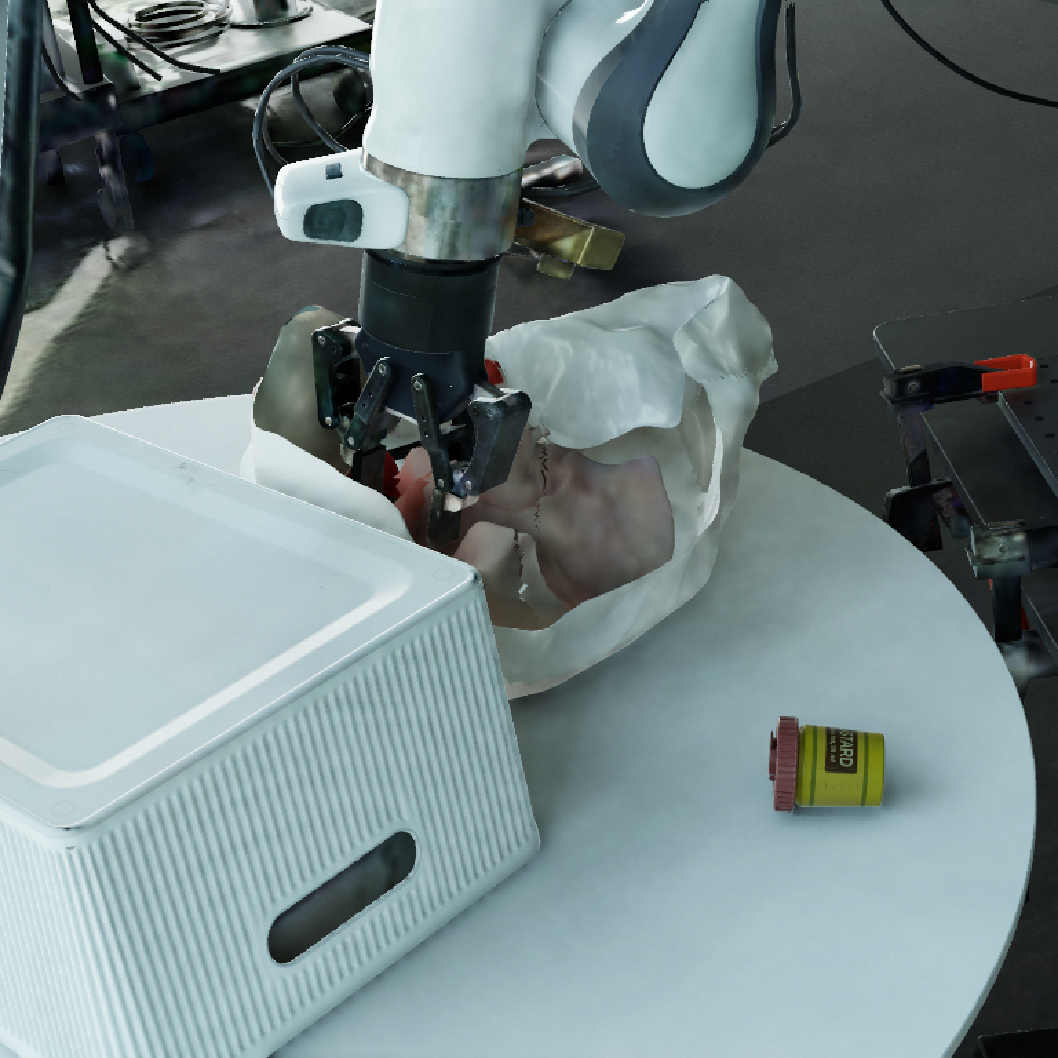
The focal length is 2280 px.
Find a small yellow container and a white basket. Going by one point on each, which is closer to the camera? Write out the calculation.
Small yellow container: at (799, 769), depth ≈ 115.6 cm
White basket: at (159, 787), depth ≈ 99.3 cm
Comparison: 99.3 < 115.6
Answer: white basket
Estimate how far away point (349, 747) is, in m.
1.071
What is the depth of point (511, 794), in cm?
115.6
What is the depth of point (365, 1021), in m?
1.080
